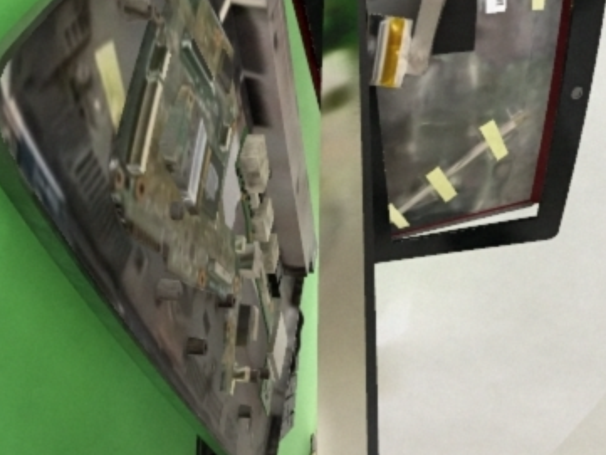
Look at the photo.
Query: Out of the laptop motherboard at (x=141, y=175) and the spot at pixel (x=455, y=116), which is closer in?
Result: The laptop motherboard at (x=141, y=175).
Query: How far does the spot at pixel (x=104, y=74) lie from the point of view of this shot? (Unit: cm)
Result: I'd estimate 12.9 centimetres.
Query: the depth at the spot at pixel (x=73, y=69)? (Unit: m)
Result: I'd estimate 0.115 metres.
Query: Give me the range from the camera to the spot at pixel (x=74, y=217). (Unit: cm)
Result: It's 12.0 centimetres away.
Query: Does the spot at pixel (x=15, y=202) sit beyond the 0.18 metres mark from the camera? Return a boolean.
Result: false
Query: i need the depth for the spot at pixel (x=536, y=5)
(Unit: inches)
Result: Its depth is about 10.7 inches.
